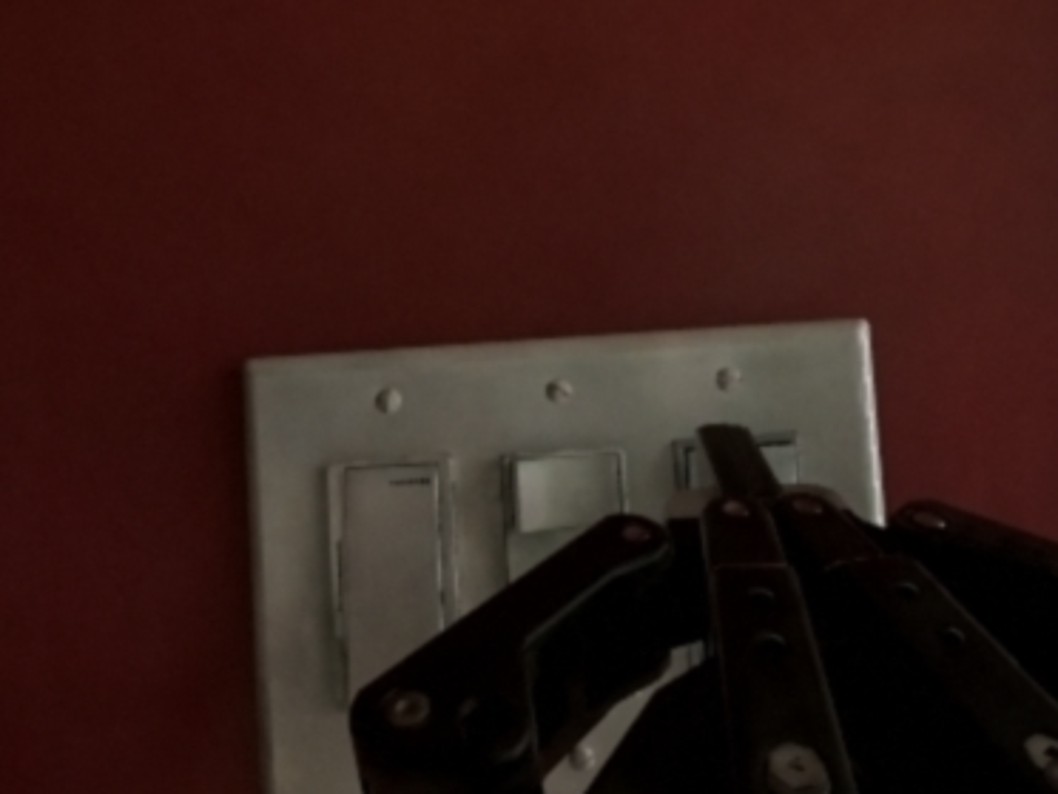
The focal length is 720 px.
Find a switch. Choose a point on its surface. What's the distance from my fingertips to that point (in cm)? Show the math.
Where the fingertips would meet: pixel (720, 461), depth ≈ 17.2 cm
Switch: pixel (556, 482), depth ≈ 18.8 cm
Forward = object depth − fingertip depth = 18.8 − 17.2 = 1.6 cm
Right of the fingertips ≈ -3.9 cm
Down from the fingertips ≈ 0.8 cm
Total distance = √(forward² + right² + down²) = √(1.6² + (-3.9)² + 0.8²) = 4.3 cm
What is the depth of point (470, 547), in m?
0.191
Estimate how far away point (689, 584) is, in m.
0.120
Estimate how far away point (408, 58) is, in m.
0.204
